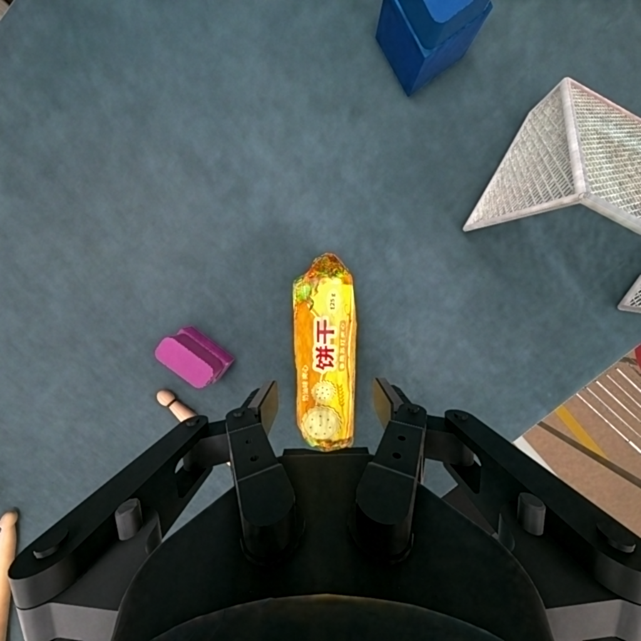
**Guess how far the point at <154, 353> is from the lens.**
I'd say 258 mm.

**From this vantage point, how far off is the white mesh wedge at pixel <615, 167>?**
About 150 mm.

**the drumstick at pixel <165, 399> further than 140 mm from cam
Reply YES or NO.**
YES.

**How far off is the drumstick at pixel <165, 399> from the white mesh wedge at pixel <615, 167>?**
Approximately 437 mm.

